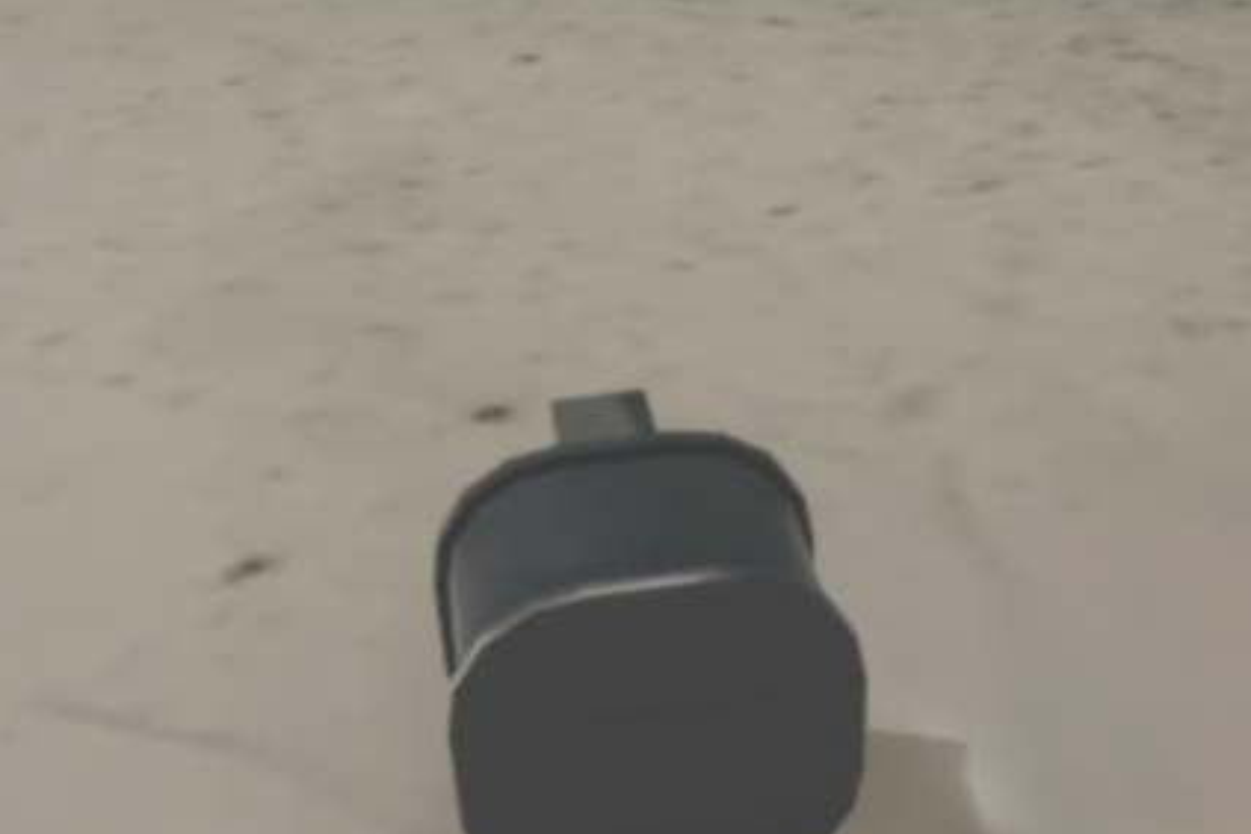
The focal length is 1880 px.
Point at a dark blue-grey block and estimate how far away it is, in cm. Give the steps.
Position in the image: (634, 660)
Edges: (447, 672), (845, 615)
Span in the image = √((845 − 447)² + (672 − 615)²) = 402 px
Real span ≈ 2.9 cm
Distance = focal length × real span / span in the image = 1880 × 2.9 / 402 = 13.6 cm
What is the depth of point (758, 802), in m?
0.14
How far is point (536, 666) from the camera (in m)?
0.13
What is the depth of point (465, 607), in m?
0.14
